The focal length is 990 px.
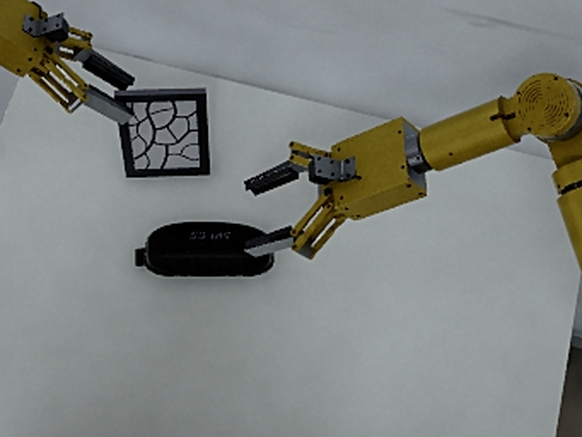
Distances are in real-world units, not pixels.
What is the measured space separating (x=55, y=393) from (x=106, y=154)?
1.087 ft

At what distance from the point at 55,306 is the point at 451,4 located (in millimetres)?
620

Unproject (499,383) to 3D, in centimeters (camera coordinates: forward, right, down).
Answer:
(126.8, 25.8, 20.5)

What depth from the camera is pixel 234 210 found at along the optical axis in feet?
4.358

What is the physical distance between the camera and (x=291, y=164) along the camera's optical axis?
3.831 feet

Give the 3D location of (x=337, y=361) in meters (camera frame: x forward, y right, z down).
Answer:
(1.266, 0.057, 0.180)

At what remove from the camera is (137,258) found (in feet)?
4.206

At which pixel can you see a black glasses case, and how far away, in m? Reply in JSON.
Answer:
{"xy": [169, 241], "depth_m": 1.252}

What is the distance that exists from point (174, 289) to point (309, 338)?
0.185m

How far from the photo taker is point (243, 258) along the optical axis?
1.250 m

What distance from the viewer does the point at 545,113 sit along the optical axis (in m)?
0.982

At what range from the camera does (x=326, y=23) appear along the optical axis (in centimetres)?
119.6

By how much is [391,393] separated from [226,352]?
213 mm

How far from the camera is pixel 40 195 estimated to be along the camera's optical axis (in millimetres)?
1321

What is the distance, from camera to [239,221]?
132.4 cm
